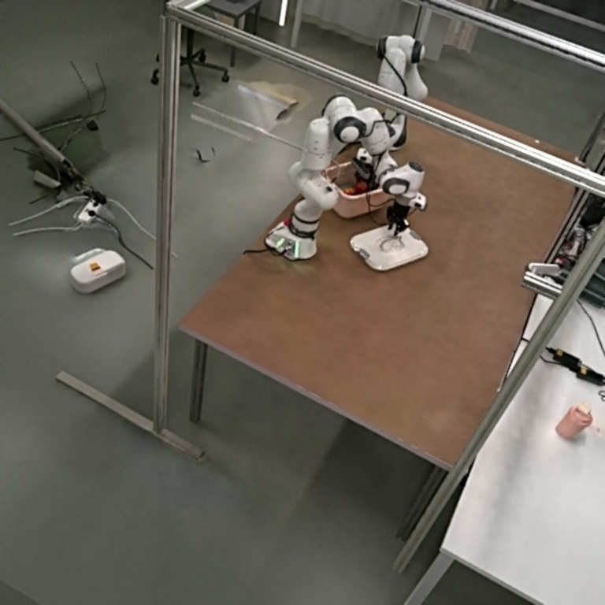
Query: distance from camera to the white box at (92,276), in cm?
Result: 359 centimeters
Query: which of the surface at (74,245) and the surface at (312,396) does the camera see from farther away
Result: The surface at (74,245)
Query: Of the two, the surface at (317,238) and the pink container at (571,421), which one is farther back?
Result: The surface at (317,238)
